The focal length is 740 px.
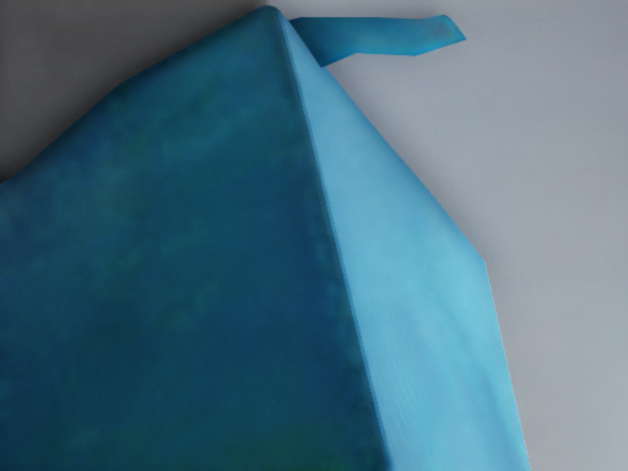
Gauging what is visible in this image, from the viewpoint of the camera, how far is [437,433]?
9.7 centimetres

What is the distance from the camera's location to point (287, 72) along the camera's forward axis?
4.43 inches

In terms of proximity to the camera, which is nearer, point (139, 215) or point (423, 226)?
point (139, 215)

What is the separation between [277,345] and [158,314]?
2.2cm

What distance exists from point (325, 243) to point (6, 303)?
2.42 inches

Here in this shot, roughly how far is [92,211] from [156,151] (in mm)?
15

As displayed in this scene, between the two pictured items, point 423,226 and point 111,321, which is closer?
point 111,321

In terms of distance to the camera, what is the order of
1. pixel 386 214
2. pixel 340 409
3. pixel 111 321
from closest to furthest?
pixel 340 409 → pixel 111 321 → pixel 386 214

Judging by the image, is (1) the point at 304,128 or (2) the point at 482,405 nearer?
(1) the point at 304,128

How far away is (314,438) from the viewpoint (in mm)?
76

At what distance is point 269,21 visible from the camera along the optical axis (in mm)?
122

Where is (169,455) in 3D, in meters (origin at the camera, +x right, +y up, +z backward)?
(-0.016, -0.025, -0.084)

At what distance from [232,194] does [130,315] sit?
0.071ft

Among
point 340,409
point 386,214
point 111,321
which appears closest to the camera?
point 340,409

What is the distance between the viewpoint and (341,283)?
0.282 ft

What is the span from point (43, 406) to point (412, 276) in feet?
0.196

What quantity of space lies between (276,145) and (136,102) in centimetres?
3.8

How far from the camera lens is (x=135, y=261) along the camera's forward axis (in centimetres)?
10.8

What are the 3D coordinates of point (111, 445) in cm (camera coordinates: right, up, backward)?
(-2.5, -2.5, -9.0)

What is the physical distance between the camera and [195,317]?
0.310 feet

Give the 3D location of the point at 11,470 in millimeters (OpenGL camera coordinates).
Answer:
(-39, -31, -97)

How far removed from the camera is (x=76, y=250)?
11.8 centimetres

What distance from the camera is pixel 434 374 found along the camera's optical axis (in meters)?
0.110
